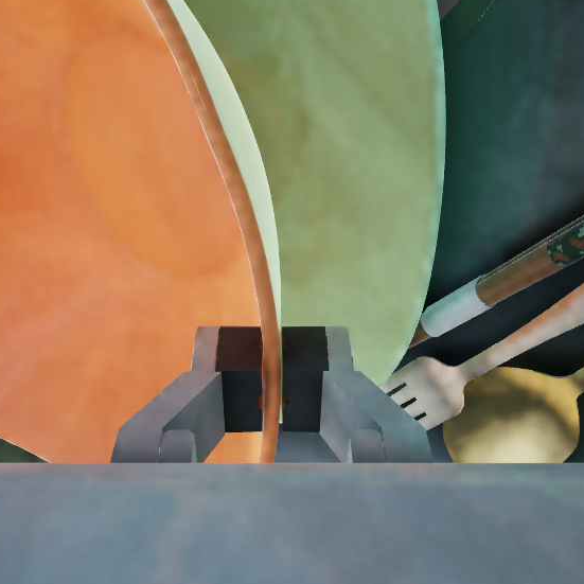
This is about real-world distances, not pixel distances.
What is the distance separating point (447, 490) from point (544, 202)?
11.1cm

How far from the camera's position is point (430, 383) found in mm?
233

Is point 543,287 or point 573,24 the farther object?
point 543,287

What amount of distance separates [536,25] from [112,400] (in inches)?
6.83

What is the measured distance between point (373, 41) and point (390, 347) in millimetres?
86

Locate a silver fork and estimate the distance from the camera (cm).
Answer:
[420, 377], 23.5 cm

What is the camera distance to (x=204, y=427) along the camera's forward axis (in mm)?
135

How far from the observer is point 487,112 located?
0.597ft

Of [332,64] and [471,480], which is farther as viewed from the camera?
[332,64]

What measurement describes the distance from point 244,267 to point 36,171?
0.320 feet

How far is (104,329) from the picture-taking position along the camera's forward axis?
24.9 cm

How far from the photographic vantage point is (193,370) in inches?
5.31

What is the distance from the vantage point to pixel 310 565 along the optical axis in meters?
0.090

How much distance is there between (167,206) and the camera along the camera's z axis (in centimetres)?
22.3

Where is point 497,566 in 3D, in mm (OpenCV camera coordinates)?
(27, 37, 91)

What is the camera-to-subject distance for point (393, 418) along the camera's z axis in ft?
0.405

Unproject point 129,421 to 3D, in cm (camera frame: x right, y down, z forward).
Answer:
(-2.9, 2.3, 12.2)

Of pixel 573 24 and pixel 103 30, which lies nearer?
pixel 573 24
